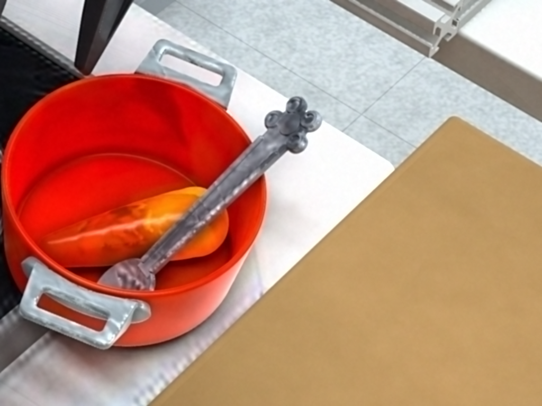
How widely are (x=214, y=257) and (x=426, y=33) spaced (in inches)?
5.47

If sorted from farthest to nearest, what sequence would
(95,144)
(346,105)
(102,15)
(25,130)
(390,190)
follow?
(346,105) > (95,144) > (25,130) > (102,15) > (390,190)

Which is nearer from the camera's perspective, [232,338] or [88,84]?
[232,338]

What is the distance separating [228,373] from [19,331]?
0.186 metres

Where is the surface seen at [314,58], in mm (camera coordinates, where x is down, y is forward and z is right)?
(-129, 1317, 39)

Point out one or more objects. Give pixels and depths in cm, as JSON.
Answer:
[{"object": "grey spoon", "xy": [235, 179], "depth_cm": 47.6}]

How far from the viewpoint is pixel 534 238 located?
33.6 cm

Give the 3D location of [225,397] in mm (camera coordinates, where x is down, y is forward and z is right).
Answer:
(40, 304, -9)

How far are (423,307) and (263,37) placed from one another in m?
1.025

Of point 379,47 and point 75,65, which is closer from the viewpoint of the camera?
point 75,65

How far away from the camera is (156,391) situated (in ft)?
1.553

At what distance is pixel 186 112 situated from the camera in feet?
1.633

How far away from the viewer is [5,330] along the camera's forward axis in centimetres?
47.7

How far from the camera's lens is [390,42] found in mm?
1336

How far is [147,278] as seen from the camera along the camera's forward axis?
1.566 ft

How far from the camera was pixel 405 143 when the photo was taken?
125.6 cm

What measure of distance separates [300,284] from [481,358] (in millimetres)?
42

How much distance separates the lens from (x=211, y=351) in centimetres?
31.1
